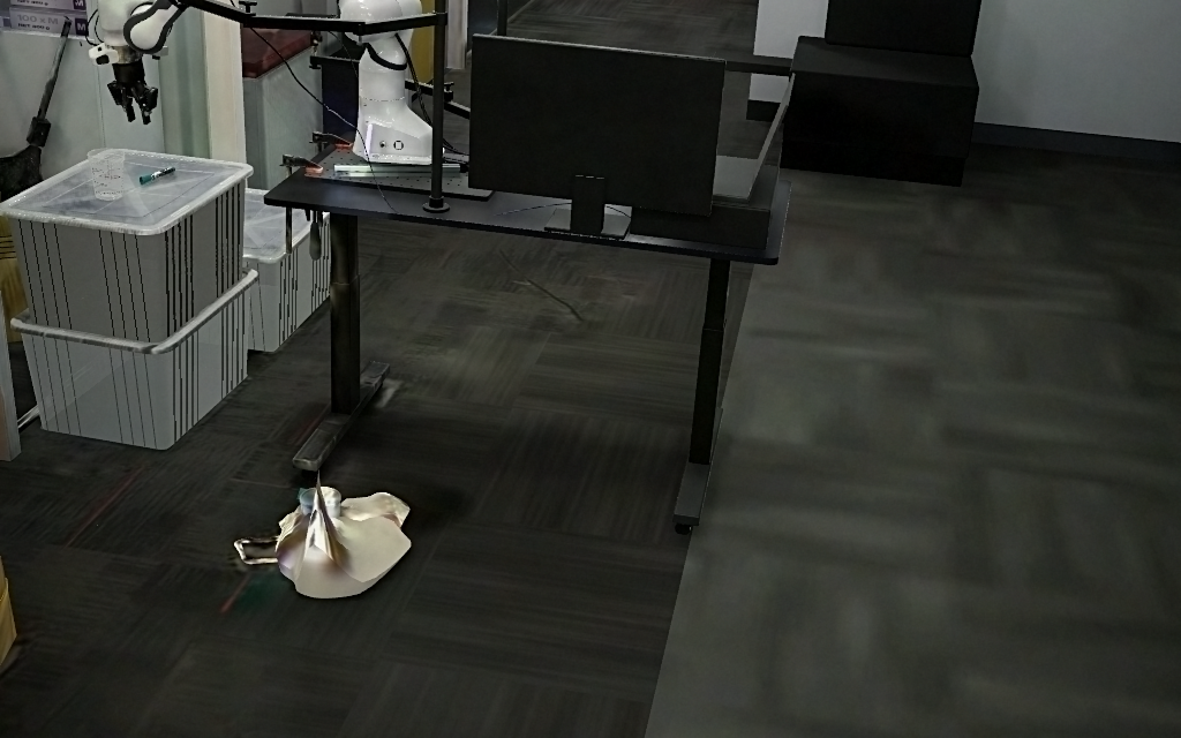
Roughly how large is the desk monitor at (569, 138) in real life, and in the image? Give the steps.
True size ≈ 55.0 cm
Endpoints: (469, 128), (717, 153)
Apparent size = √((717 - 469)² + (153 - 128)²) = 249 px
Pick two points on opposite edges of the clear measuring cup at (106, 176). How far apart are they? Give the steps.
True size ≈ 13.8 cm
Endpoints: (106, 149), (106, 200)
Apparent size = 200 - 149 = 51 px
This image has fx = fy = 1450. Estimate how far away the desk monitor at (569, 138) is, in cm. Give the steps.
Distance from the camera = focal length · true size / apparent size = 1450 · 55.0 / 249 = 320.3 cm
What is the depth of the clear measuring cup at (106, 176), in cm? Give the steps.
Distance from the camera = focal length · true size / apparent size = 1450 · 13.8 / 51 = 392.4 cm
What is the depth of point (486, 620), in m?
3.164
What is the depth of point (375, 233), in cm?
533.7
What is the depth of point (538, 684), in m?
2.972
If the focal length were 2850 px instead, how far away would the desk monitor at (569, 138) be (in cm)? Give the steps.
Distance from the camera = focal length · true size / apparent size = 2850 · 55.0 / 249 = 629.5 cm
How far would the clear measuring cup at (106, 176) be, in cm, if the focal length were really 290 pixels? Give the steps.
Distance from the camera = focal length · true size / apparent size = 290 · 13.8 / 51 = 78.5 cm
